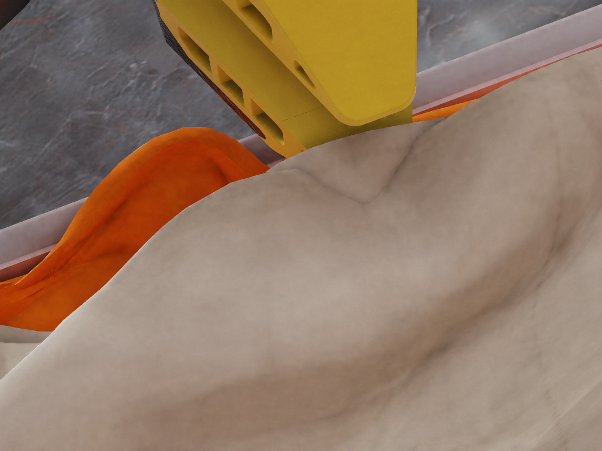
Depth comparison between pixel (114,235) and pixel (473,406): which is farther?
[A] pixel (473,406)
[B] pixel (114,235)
[B]
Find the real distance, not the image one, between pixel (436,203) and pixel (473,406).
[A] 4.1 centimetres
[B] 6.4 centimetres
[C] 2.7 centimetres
[A]
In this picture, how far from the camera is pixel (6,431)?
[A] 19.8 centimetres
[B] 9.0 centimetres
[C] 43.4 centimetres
[C]
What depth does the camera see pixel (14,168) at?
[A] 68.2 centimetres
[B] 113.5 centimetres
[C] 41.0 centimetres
[A]
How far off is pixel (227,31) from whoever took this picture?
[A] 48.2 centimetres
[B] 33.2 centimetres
[A]
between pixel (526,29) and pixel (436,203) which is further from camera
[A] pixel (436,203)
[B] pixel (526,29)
[B]
